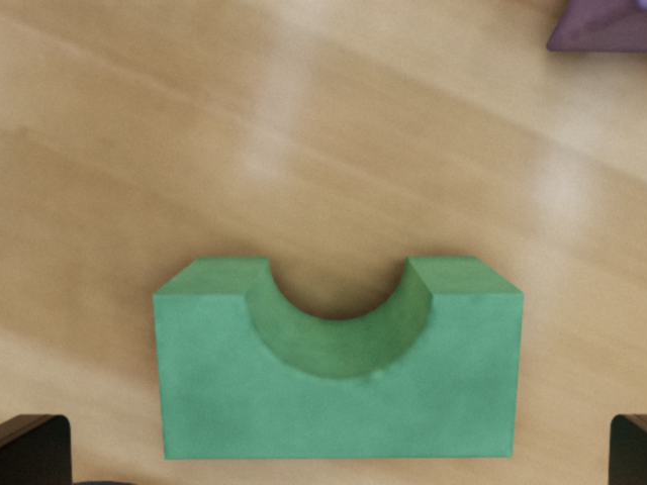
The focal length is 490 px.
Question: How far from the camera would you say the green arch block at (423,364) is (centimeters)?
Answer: 9.8 cm

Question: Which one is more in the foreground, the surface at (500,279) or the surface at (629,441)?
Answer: the surface at (629,441)

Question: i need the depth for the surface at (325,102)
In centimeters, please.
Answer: 12.4 cm

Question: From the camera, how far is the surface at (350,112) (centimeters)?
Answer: 12.5 cm

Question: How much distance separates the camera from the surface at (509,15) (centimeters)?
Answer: 11.9 cm

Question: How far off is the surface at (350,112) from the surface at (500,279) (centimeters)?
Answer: 5.5 cm

